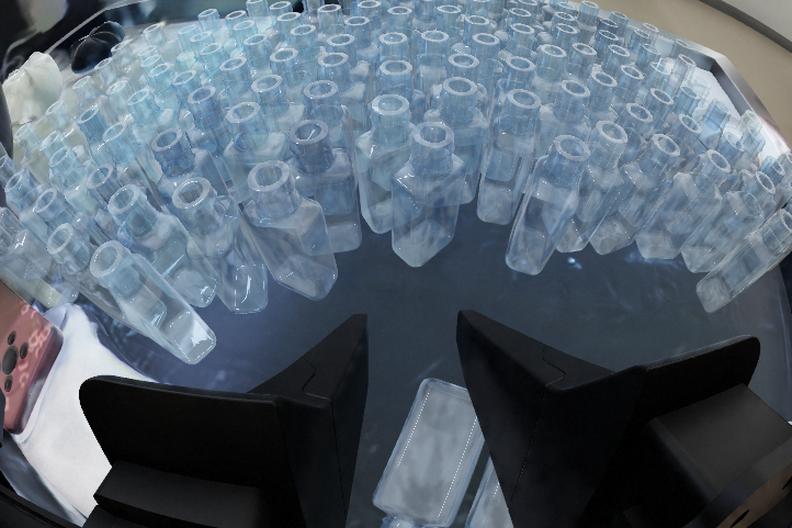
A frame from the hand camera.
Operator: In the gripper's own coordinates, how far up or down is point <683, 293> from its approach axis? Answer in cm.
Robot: Down 3.1 centimetres
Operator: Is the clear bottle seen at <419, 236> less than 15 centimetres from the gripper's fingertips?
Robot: Yes
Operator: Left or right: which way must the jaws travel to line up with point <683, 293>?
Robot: Right
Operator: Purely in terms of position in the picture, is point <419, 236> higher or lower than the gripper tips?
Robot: Higher
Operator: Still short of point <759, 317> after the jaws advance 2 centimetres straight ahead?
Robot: Yes
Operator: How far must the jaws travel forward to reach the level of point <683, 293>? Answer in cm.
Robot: Approximately 7.1 centimetres
